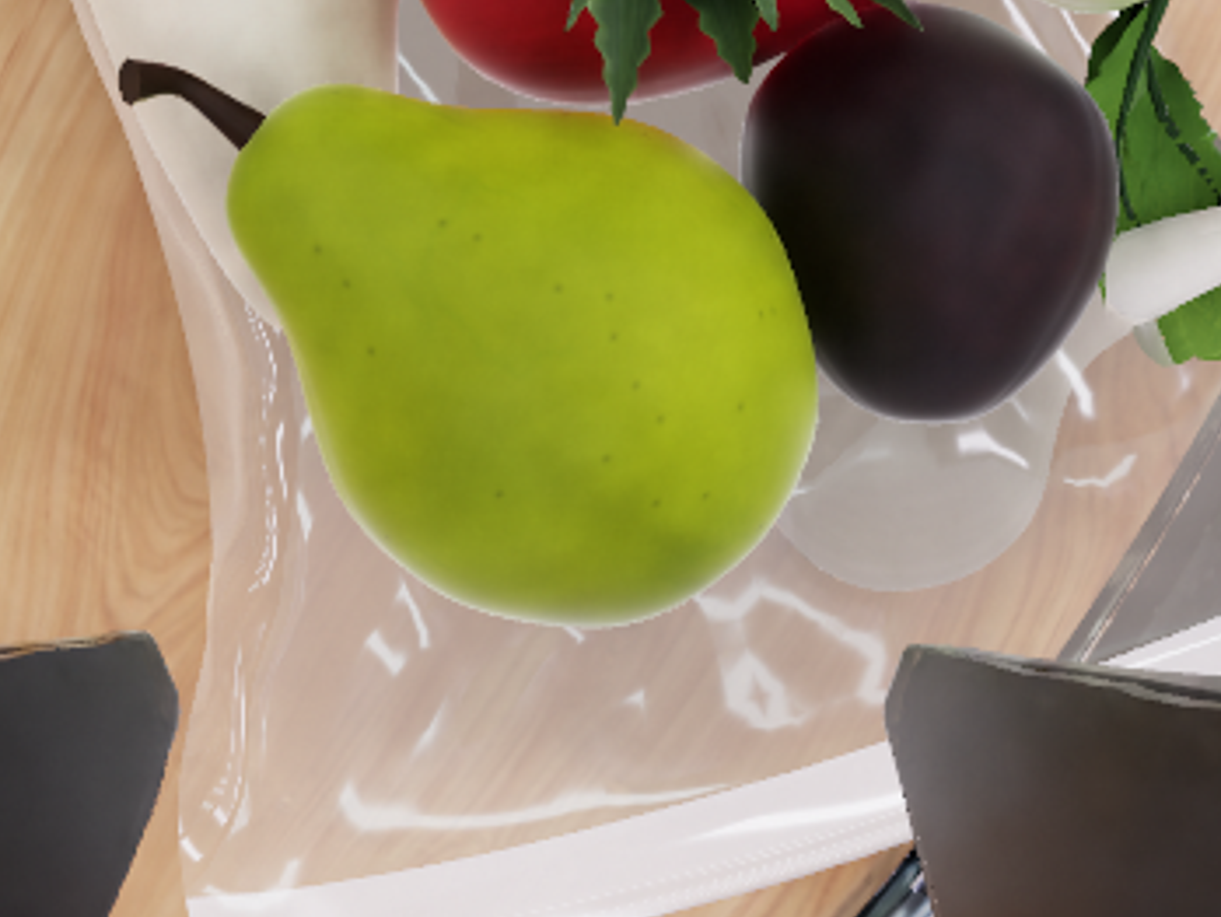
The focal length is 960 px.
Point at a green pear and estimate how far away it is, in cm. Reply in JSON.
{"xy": [579, 309], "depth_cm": 9.9}
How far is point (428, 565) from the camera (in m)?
0.114
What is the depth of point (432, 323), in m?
0.099
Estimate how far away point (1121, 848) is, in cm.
5.2
